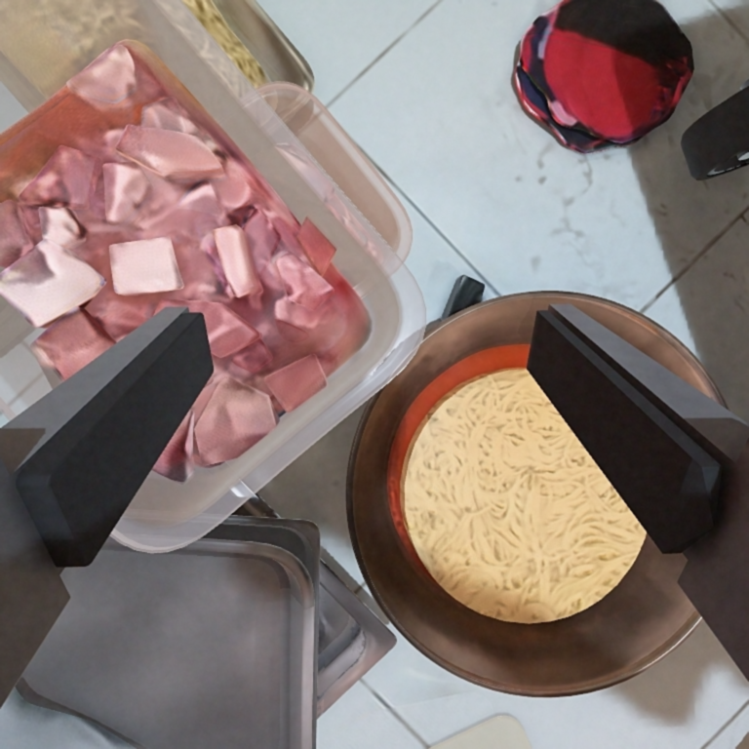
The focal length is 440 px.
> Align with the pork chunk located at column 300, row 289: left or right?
left
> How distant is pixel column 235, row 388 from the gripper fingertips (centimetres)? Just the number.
27.4
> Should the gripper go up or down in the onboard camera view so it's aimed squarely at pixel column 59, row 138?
up
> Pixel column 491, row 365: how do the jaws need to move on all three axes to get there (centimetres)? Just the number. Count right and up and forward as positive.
12.8, -16.6, 31.6
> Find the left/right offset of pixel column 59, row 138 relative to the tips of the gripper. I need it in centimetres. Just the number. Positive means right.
-23.0
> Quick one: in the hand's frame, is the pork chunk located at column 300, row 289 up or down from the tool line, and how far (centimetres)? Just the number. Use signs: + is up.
-6.8
